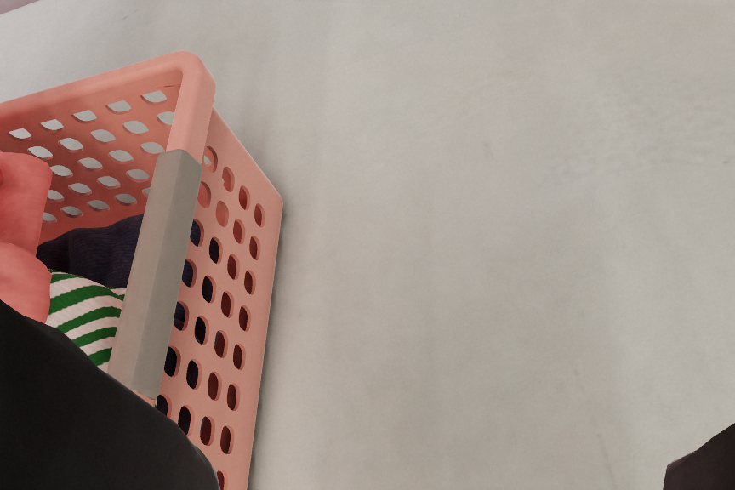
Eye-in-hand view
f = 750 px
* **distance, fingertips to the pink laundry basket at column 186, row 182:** 217 mm
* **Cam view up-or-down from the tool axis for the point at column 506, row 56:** up
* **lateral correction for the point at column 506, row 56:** right 34 mm
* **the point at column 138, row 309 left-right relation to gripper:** left
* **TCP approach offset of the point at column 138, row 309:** 158 mm
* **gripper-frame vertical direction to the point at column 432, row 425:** down
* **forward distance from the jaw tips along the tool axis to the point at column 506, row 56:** 306 mm
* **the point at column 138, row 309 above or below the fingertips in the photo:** above
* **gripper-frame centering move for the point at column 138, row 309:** left 96 mm / down 42 mm
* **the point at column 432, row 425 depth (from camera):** 284 mm
